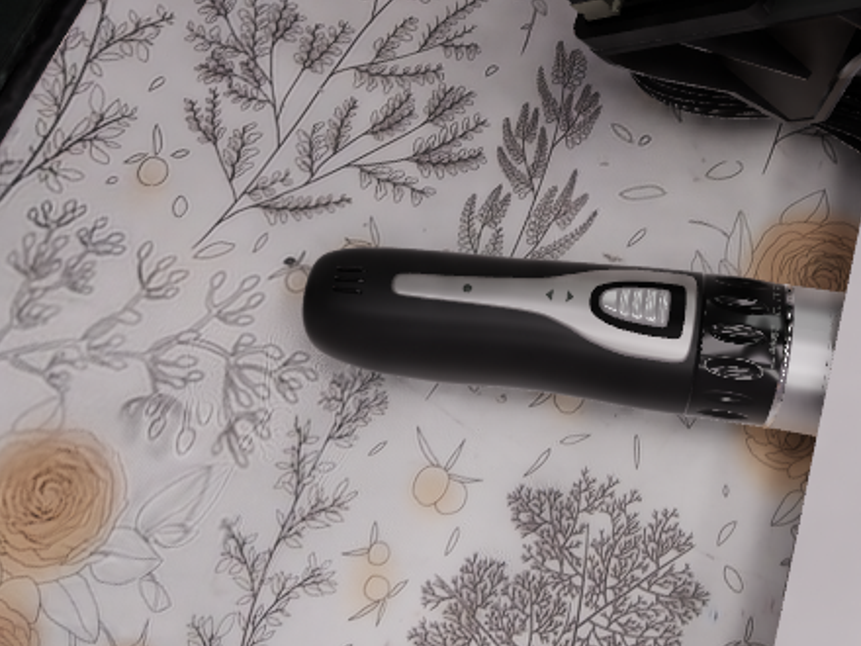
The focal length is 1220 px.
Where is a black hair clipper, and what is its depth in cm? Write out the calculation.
Pixel: (409, 327)
Edges: (305, 289), (831, 363)
Size in the image = √((831 - 305)² + (363 - 289)²) = 531 px
Physical size ≈ 13.2 cm
Distance = focal length × physical size / size in the image = 1220 × 13.2 / 531 = 30.3 cm
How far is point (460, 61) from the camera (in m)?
0.362
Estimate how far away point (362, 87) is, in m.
0.360
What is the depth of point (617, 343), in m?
0.297
